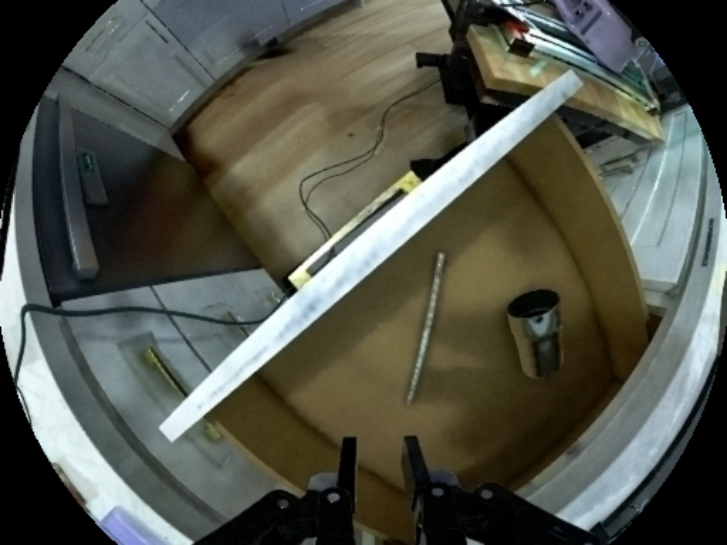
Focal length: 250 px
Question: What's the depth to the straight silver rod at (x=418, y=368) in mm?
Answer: 280

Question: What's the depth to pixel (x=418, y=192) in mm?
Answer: 135

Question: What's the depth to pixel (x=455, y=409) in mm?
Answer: 292

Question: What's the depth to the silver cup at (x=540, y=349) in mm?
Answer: 227

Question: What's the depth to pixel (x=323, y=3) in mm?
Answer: 739

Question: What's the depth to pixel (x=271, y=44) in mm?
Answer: 899

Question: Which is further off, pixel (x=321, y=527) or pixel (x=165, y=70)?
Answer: pixel (x=165, y=70)

